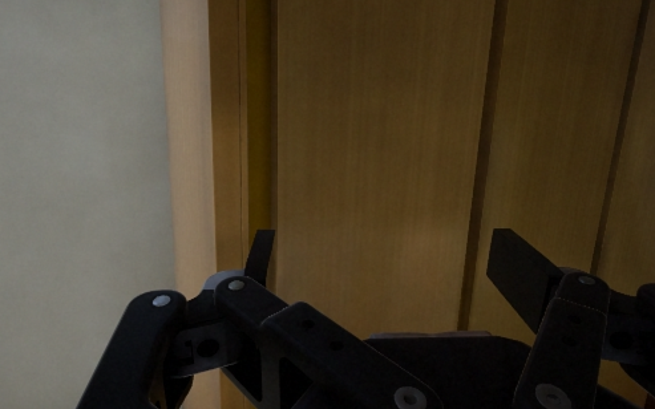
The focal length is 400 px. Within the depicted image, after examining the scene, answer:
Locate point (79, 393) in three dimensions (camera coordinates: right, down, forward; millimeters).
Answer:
(-505, 381, 843)

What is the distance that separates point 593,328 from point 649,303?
35 millimetres

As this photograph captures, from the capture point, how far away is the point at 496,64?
37.6cm

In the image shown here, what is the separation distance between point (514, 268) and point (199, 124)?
266 mm

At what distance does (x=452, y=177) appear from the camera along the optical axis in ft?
1.25

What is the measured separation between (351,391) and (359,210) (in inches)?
10.85

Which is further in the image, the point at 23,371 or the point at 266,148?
the point at 23,371

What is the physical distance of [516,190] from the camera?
42.6cm

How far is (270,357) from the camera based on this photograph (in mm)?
93

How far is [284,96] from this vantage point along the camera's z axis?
0.29m

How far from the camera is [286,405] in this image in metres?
0.10

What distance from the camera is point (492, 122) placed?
0.39 meters

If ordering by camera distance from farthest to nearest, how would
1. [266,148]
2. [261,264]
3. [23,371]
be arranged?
[23,371] > [266,148] > [261,264]

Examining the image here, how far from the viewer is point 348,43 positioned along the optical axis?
0.989 feet

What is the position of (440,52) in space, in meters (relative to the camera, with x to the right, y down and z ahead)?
(0.098, -0.133, 0.339)

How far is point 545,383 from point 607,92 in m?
0.50

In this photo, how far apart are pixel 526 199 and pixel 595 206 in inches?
5.11

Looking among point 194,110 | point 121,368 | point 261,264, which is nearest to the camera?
point 121,368

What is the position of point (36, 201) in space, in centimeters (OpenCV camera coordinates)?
(-51.0, -0.9, 70.8)

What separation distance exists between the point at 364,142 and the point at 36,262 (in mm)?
707

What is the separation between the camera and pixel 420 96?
34.2 centimetres

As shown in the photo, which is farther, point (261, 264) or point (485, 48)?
point (485, 48)

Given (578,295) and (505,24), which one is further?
(505,24)
